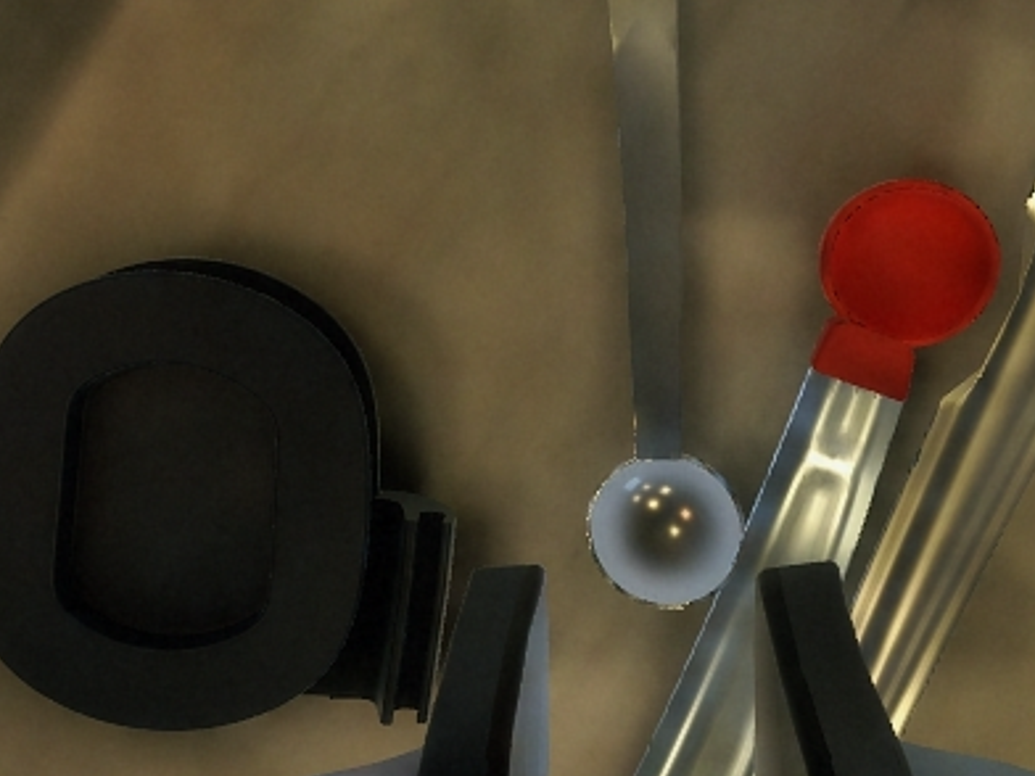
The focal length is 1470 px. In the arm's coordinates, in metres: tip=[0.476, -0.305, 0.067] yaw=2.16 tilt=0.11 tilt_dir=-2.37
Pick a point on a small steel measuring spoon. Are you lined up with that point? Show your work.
Small steel measuring spoon: at (640, 510)
Spot straight below the gripper: (656, 445)
Gap right in the image ≈ -0.002 m
Gap up in the image ≈ -0.012 m
Image right, in the arm's axes = (cos(yaw), sin(yaw)) = (cos(2.16), sin(2.16)) = (-0.556, 0.831)
Image up, in the arm's axes = (-sin(yaw), cos(yaw)) = (-0.831, -0.556)
Move = gap right · image right + gap up · image up = -0.002 · (-0.556, 0.831) + (-0.012) · (-0.831, -0.556) = (0.011, 0.005) m
Goal = tip + move = (0.476, -0.305) + (0.011, 0.005) = (0.487, -0.300) m
Distance to move = √(0.011² + 0.005²) = 0.012 m
Lined up (within 0.02 m)? 0.012 < 0.02, so yes
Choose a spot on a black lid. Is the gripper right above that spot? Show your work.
Black lid: at (209, 484)
Spot straight below the gripper: (656, 445)
Gap right in the image ≈ -0.060 m
Gap up in the image ≈ -0.004 m
Image right, in the arm's axes = (cos(yaw), sin(yaw)) = (cos(2.16), sin(2.16)) = (-0.556, 0.831)
Image up, in the arm's axes = (-sin(yaw), cos(yaw)) = (-0.831, -0.556)
Move = gap right · image right + gap up · image up = -0.060 · (-0.556, 0.831) + (-0.004) · (-0.831, -0.556) = (0.037, -0.048) m
Goal = tip + move = (0.476, -0.305) + (0.037, -0.048) = (0.513, -0.353) m
Distance to move = √(0.037² + (-0.048)²) = 0.061 m
Lined up (within 0.02 m)? 0.061 ≥ 0.02, so no
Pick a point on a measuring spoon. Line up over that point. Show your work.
Measuring spoon: at (925, 241)
Spot straight below the gripper: (656, 445)
Gap right in the image ≈ 0.038 m
Gap up in the image ≈ 0.028 m
Image right, in the arm's axes = (cos(yaw), sin(yaw)) = (cos(2.16), sin(2.16)) = (-0.556, 0.831)
Image up, in the arm's axes = (-sin(yaw), cos(yaw)) = (-0.831, -0.556)
Move = gap right · image right + gap up · image up = 0.038 · (-0.556, 0.831) + 0.028 · (-0.831, -0.556) = (-0.044, 0.016) m
Goal = tip + move = (0.476, -0.305) + (-0.044, 0.016) = (0.432, -0.289) m
Distance to move = √((-0.044)² + 0.016²) = 0.047 m
Already lined up (within 0.02 m)? 0.047 ≥ 0.02, so no
